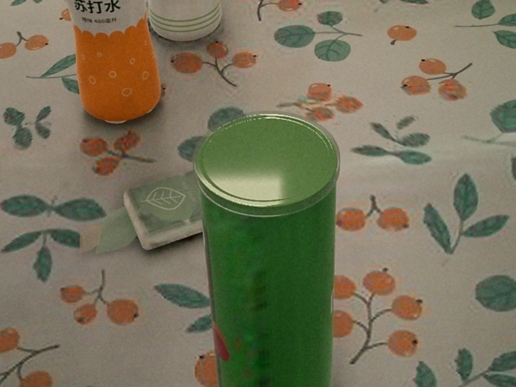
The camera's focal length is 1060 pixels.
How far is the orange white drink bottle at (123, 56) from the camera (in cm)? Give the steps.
Actual size ≈ 6.1 cm
Opposite edges: (76, 64), (154, 52)
Size in pixels = √((154 - 76)² + (64 - 52)²) = 79 px
Depth = focal length × actual size / size in pixels = 1060 × 6.1 / 79 = 81.8 cm
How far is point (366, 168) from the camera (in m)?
0.776
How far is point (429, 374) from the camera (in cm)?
63.7
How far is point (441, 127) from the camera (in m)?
0.802
